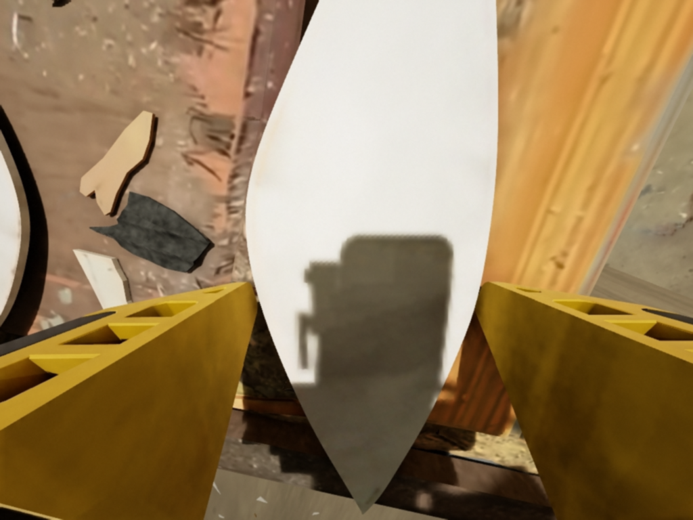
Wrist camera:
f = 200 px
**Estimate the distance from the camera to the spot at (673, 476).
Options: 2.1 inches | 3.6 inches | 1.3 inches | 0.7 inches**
1.3 inches

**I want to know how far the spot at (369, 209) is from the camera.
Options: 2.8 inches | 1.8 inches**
2.8 inches

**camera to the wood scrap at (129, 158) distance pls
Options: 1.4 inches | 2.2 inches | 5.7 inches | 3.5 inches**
3.5 inches

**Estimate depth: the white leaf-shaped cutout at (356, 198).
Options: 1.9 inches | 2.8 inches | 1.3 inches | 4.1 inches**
2.8 inches

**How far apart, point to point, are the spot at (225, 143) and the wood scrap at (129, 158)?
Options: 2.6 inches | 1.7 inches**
1.7 inches

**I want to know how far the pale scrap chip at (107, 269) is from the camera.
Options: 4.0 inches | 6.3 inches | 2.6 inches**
4.0 inches

